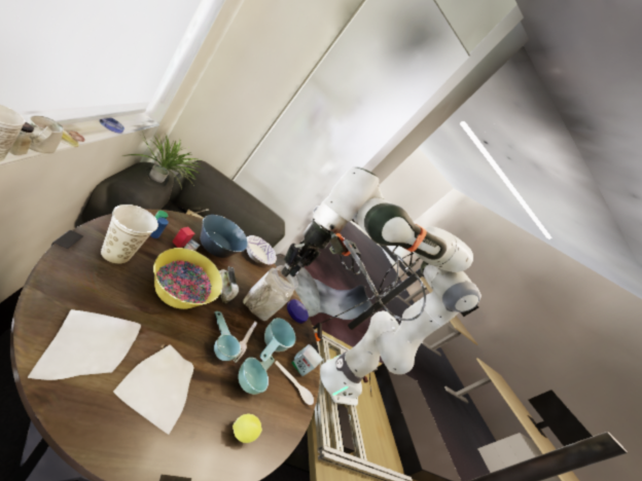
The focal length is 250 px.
From the viewpoint of this photo, the dark blue bowl at (223, 239) is 0.897 m away.
The scene depth at the patterned paper cup at (126, 233) is 0.490 m.
The rice jar at (261, 303) and the mug at (45, 135) are 0.915 m apart.
For the rice jar at (261, 303) versus the point at (88, 389), the deeper object is the rice jar at (261, 303).
